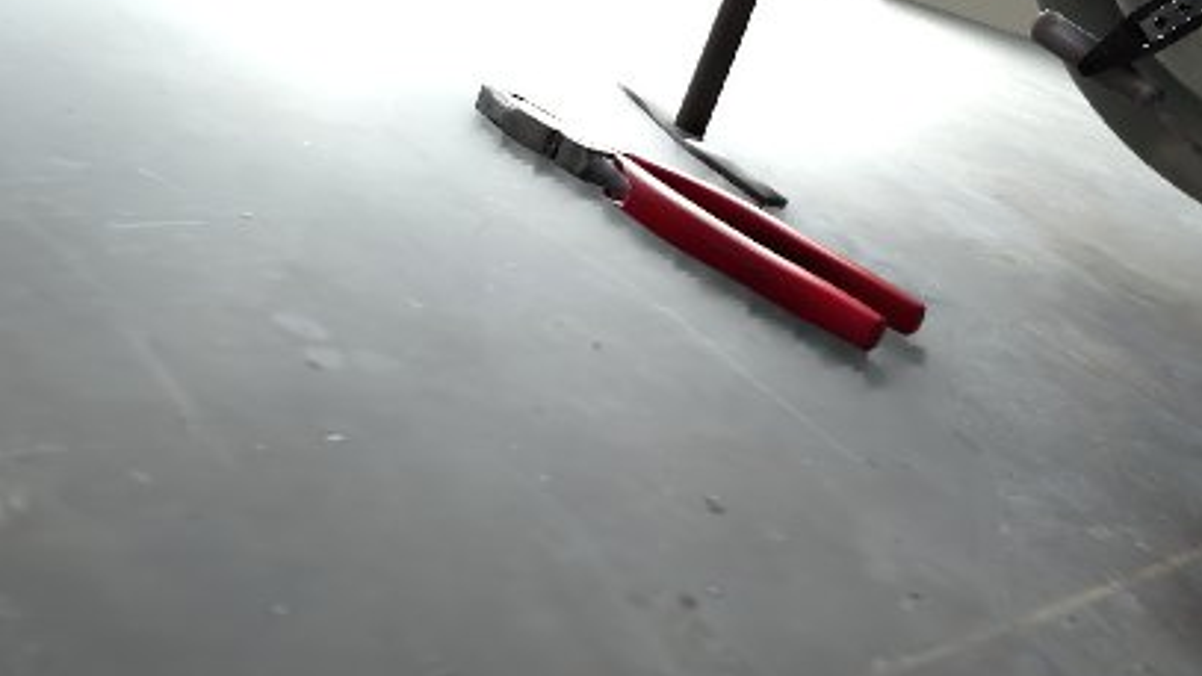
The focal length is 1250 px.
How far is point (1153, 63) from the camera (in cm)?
80.0
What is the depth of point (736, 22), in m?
0.68
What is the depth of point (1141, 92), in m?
0.55
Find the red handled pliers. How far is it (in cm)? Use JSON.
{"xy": [736, 240], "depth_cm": 50.0}
